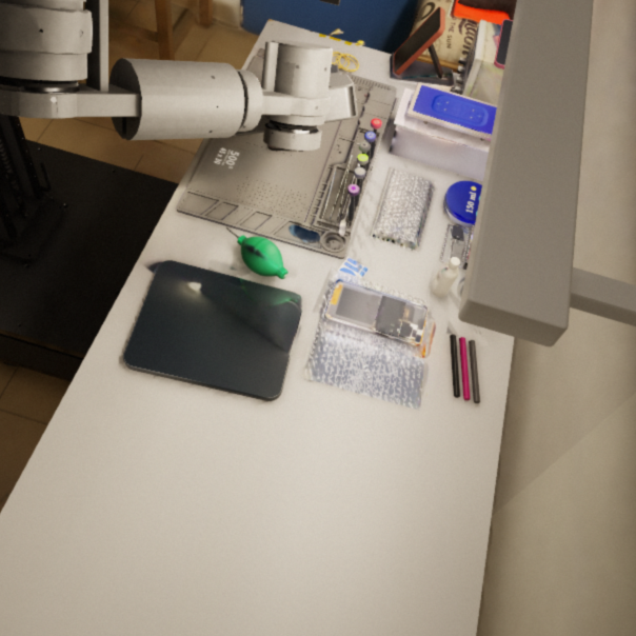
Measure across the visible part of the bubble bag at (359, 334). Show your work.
Physical size ≈ 18.1 cm
Edge pixels: (316, 322), (425, 353)
Size in the image = √((425 − 316)² + (353 − 322)²) = 113 px
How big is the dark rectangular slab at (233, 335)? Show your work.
Physical size ≈ 24.2 cm
Edge pixels: (140, 312), (292, 350)
Size in the image = √((292 − 140)² + (350 − 312)²) = 157 px
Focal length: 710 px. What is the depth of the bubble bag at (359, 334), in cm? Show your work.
Depth = focal length × physical size ÷ size in the image = 710 × 18.1 ÷ 113 = 113.7 cm
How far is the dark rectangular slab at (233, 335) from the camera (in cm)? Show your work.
Depth = focal length × physical size ÷ size in the image = 710 × 24.2 ÷ 157 = 109.4 cm
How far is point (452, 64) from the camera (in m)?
1.688
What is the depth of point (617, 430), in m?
0.747
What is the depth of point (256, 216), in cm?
124.2
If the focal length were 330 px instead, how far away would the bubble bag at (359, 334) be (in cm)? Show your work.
Depth = focal length × physical size ÷ size in the image = 330 × 18.1 ÷ 113 = 52.9 cm
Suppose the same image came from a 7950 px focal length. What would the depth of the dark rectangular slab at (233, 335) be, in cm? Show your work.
Depth = focal length × physical size ÷ size in the image = 7950 × 24.2 ÷ 157 = 1225.4 cm
